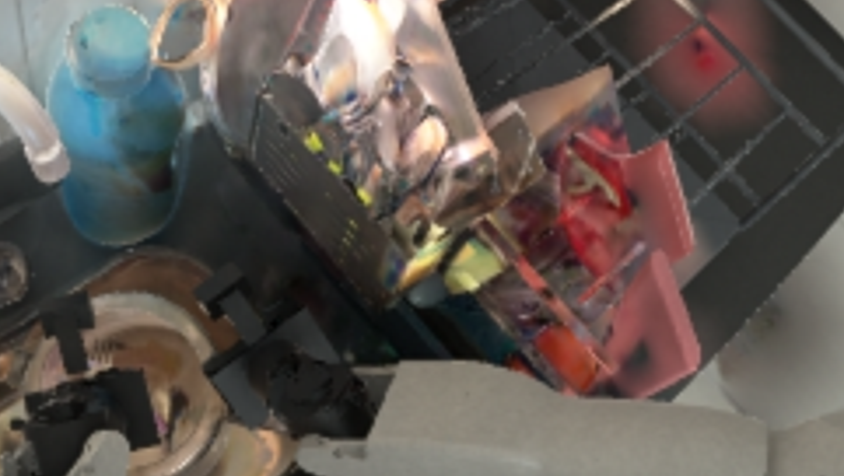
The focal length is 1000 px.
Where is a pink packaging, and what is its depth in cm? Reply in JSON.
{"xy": [649, 208], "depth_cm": 86.5}
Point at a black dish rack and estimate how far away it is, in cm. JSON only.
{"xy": [495, 71], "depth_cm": 118.2}
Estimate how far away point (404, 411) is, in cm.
69.3
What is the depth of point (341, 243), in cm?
80.9
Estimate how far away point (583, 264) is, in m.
0.91
